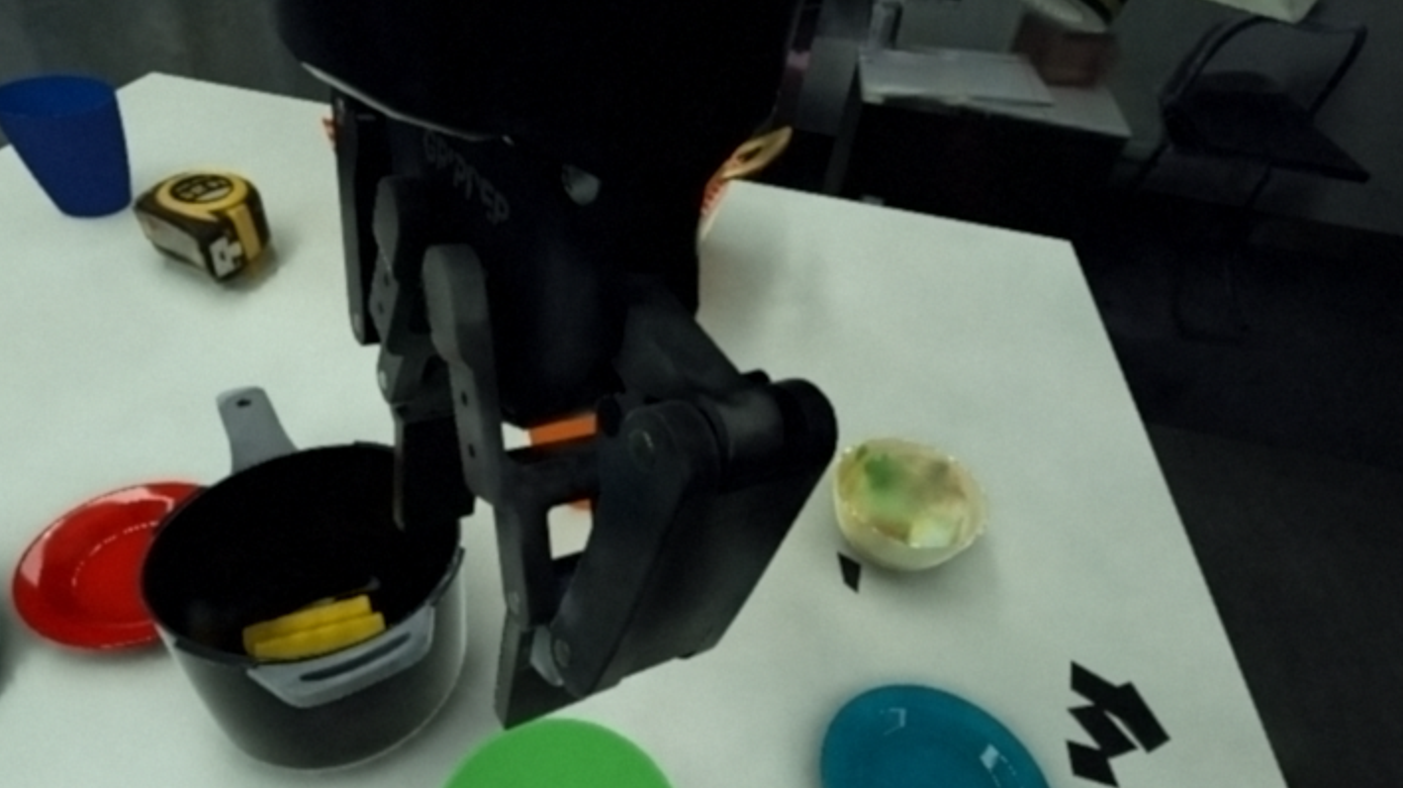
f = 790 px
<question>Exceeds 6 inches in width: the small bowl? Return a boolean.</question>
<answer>false</answer>
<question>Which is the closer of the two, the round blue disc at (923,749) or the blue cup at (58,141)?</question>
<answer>the round blue disc</answer>
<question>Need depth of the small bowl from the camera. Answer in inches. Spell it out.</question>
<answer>eighteen inches</answer>
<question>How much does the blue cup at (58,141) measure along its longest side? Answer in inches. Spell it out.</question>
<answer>four inches</answer>
